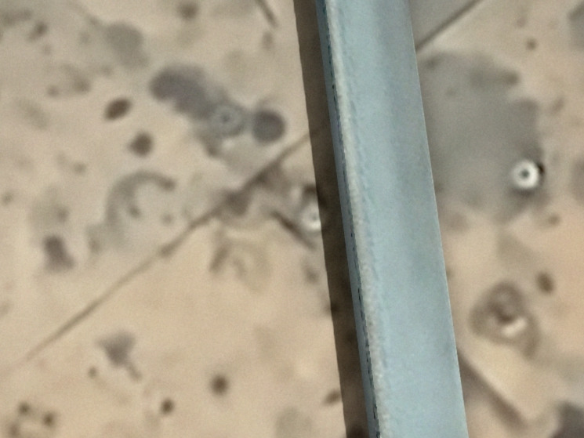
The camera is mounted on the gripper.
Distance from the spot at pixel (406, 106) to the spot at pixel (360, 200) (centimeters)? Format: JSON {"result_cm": 2.6}
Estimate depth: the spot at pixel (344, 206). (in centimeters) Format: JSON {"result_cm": 18.2}
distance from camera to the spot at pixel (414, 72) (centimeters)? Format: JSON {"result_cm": 17.7}
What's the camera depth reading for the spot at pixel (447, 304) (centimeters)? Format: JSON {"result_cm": 17.1}
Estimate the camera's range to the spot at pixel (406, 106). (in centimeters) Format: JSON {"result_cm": 17.6}
